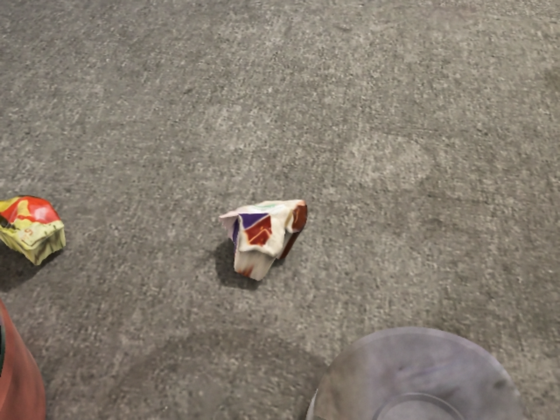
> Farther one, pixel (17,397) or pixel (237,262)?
Comparing pixel (17,397) with pixel (237,262), the object at greater depth is pixel (237,262).
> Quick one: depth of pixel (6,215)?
The picture puts pixel (6,215) at a depth of 48.5 cm.
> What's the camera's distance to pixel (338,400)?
Along the camera's viewing axis, pixel (338,400) is 35.6 cm out.
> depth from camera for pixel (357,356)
The range from the camera to pixel (357,356) is 37.3 cm.
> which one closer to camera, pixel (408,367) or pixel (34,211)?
Between pixel (408,367) and pixel (34,211), the one more in the foreground is pixel (408,367).
